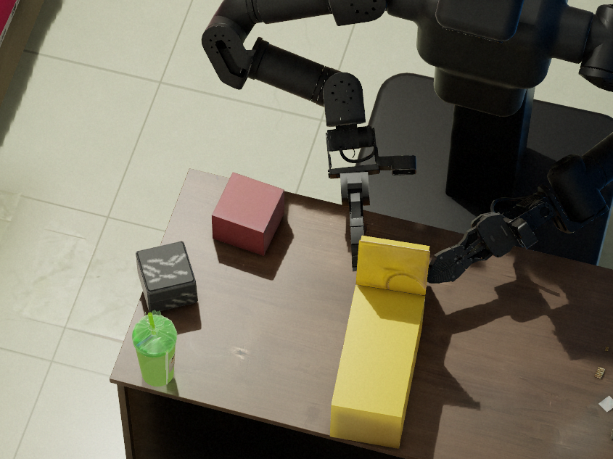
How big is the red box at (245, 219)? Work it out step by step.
True size ≈ 13.6 cm
Edge pixels: (237, 246), (259, 181)
Size in pixels = √((259 - 237)² + (246 - 181)²) = 69 px
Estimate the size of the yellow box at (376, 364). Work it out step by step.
True size ≈ 38.5 cm
Edge pixels: (363, 442), (398, 240)
Size in pixels = √((398 - 363)² + (442 - 240)²) = 205 px
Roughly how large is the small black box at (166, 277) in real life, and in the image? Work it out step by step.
True size ≈ 12.4 cm
Edge pixels: (159, 245), (174, 307)
Size in pixels = √((174 - 159)² + (307 - 245)²) = 64 px
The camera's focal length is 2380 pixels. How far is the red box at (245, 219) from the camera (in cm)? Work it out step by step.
Depth = focal length × true size / size in pixels = 2380 × 13.6 / 69 = 469.1 cm
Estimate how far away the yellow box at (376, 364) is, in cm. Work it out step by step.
Depth = focal length × true size / size in pixels = 2380 × 38.5 / 205 = 447.0 cm
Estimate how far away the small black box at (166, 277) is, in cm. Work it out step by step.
Depth = focal length × true size / size in pixels = 2380 × 12.4 / 64 = 461.1 cm
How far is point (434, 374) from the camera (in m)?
4.588
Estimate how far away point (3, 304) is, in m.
5.583
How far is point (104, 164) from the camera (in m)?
5.773
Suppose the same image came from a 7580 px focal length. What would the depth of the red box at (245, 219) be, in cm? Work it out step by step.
Depth = focal length × true size / size in pixels = 7580 × 13.6 / 69 = 1494.0 cm
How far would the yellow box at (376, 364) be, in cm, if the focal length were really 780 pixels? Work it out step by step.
Depth = focal length × true size / size in pixels = 780 × 38.5 / 205 = 146.5 cm
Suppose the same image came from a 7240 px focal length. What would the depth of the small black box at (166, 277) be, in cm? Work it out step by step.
Depth = focal length × true size / size in pixels = 7240 × 12.4 / 64 = 1402.8 cm
